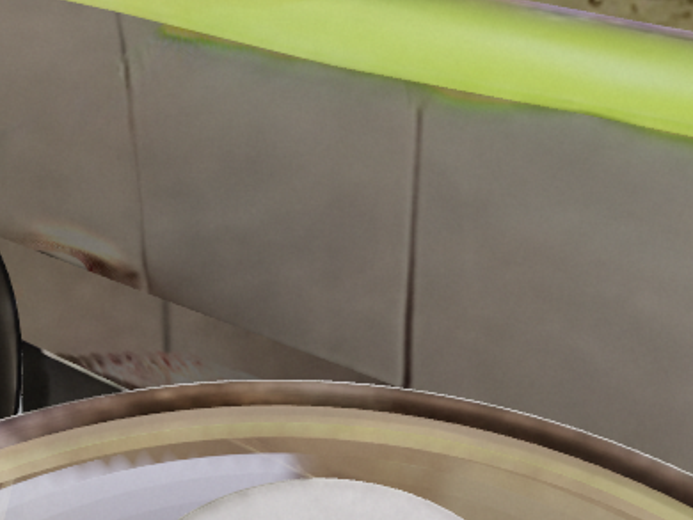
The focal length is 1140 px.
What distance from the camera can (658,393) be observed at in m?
0.439

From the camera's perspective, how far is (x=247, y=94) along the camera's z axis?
0.488 meters

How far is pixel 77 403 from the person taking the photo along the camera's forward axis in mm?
250

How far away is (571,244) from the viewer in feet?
1.412

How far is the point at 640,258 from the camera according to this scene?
417 millimetres

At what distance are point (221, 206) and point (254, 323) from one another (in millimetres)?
62

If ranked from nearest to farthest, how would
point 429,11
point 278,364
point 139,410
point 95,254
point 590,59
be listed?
point 139,410, point 590,59, point 429,11, point 95,254, point 278,364

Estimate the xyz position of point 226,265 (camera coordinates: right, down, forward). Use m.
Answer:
(-0.057, 0.002, 0.544)

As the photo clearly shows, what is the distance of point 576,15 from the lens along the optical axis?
48.5 centimetres

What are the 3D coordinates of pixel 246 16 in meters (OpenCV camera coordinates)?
(-0.043, -0.105, 0.489)

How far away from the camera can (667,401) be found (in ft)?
1.440

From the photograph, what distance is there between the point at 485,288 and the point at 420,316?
0.127 ft

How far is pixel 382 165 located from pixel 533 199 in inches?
2.62

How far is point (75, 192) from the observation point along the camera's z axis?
0.585m

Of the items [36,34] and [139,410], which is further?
[36,34]

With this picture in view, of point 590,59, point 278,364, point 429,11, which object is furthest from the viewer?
point 278,364

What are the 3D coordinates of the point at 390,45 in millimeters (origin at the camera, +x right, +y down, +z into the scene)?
(18, -86, 457)

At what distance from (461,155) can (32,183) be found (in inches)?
10.49

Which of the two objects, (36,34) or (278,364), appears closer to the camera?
(36,34)

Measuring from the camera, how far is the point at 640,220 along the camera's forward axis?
0.410 m

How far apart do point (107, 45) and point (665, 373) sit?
0.285 m

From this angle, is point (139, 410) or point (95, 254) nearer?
point (139, 410)

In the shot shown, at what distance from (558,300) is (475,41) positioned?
10.9 cm
